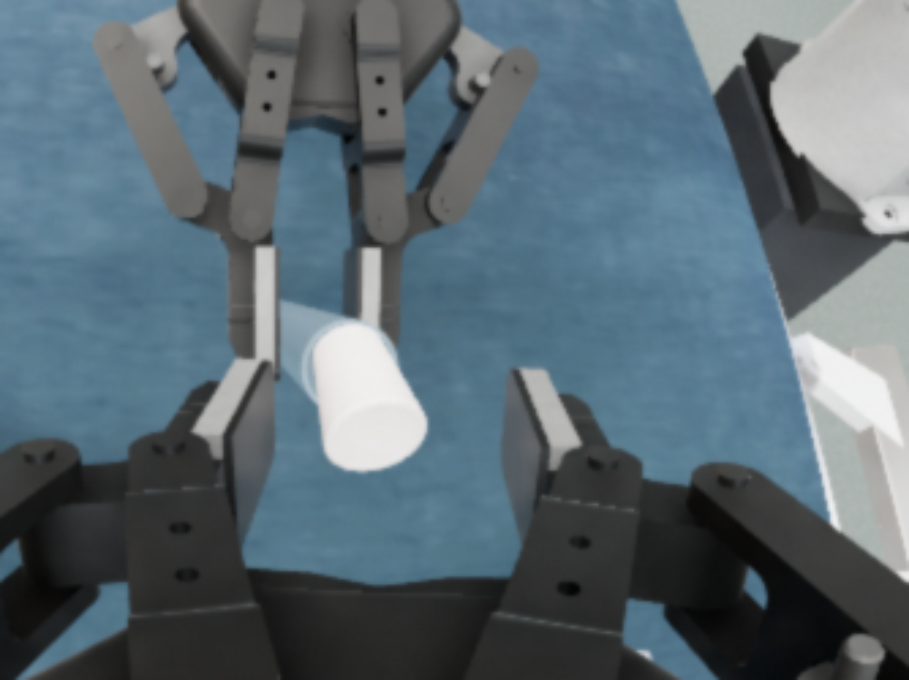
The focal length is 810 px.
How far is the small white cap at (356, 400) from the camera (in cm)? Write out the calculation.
Actual span ≈ 3.0 cm
Edges: (321, 338), (393, 464)
Apparent span = √((393 - 321)² + (464 - 338)²) = 145 px
Depth = focal length · actual span / apparent span = 810 · 3.0 / 145 = 16.8 cm
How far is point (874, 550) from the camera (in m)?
1.258
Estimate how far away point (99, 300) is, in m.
0.396
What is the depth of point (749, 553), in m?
0.093
